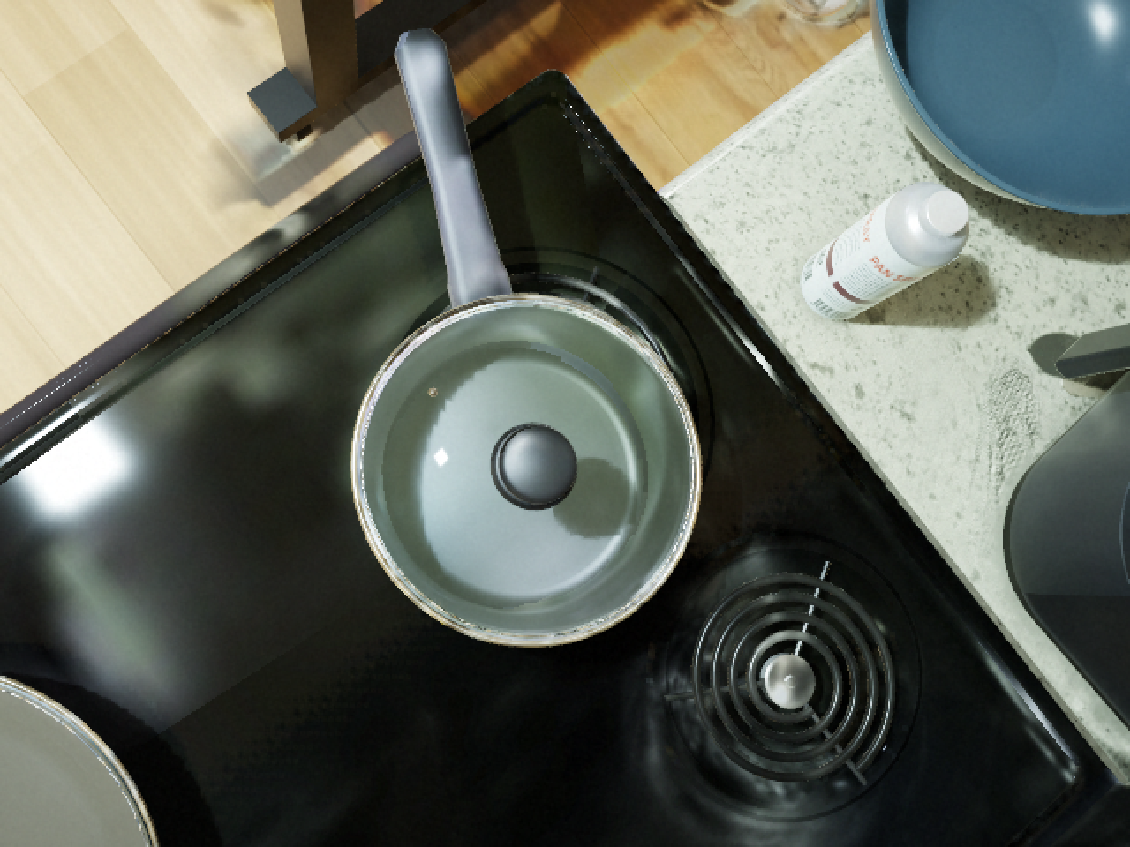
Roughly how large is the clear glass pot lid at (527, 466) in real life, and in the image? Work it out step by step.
Real size ≈ 19.6 cm
Edges: (527, 295), (527, 647)
Apparent size = 647 − 295 = 352 px
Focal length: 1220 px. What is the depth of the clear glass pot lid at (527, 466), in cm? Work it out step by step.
Depth = focal length × real size ÷ apparent size = 1220 × 19.6 ÷ 352 = 67.9 cm
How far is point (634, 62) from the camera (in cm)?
184.9
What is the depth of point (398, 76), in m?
1.793
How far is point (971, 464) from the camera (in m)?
0.884
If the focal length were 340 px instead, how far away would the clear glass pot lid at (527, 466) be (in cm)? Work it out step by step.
Depth = focal length × real size ÷ apparent size = 340 × 19.6 ÷ 352 = 18.9 cm
